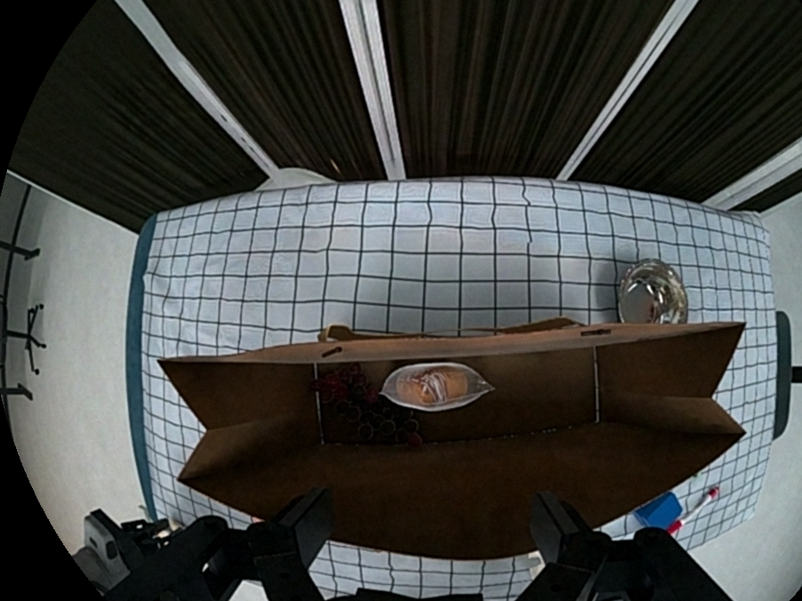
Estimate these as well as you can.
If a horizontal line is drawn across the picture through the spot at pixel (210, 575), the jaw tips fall above it.
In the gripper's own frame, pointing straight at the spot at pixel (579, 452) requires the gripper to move down.
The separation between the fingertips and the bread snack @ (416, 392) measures 20 centimeters.
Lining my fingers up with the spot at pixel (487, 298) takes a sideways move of 6 centimeters right.
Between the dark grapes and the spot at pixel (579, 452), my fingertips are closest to the spot at pixel (579, 452).
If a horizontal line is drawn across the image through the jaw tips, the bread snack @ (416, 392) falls above it.
